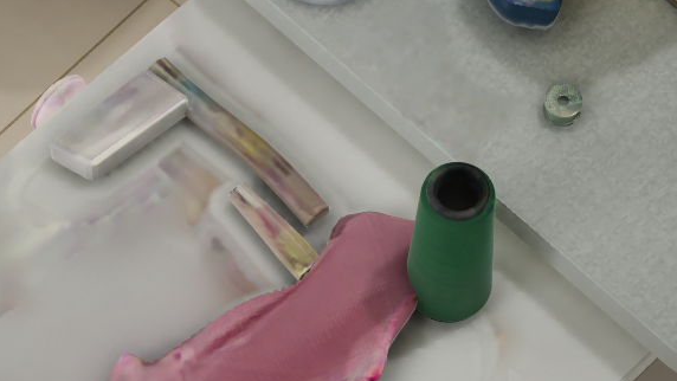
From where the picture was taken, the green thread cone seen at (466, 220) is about 1.51 metres away.
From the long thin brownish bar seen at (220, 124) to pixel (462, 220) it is 0.19 metres.
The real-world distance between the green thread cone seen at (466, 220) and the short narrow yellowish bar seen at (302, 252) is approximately 0.13 metres.
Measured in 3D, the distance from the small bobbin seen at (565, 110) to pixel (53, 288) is 0.29 metres.
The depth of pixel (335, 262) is 1.59 metres.
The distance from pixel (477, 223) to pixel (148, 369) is 0.19 metres.
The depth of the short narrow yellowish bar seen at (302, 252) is 1.60 metres.
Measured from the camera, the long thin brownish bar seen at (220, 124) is 1.64 metres away.
